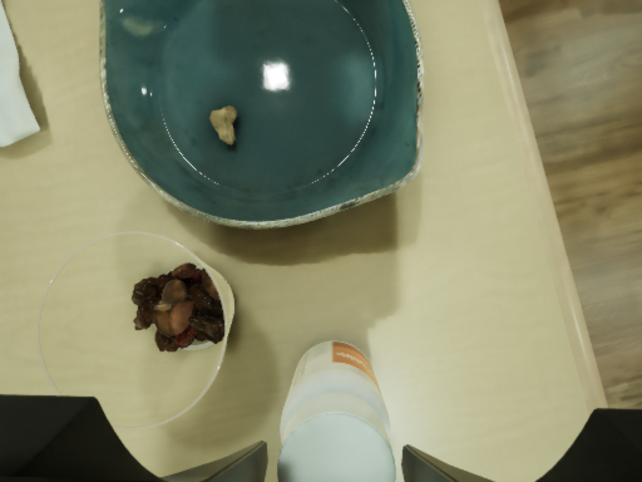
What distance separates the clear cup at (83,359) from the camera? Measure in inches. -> 6.5 inches
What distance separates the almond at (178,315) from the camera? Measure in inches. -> 7.7 inches
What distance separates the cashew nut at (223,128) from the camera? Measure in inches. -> 7.7 inches
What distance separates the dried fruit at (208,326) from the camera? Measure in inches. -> 7.6 inches
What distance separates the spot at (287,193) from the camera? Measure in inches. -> 8.0 inches
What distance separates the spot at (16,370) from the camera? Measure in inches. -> 8.6 inches
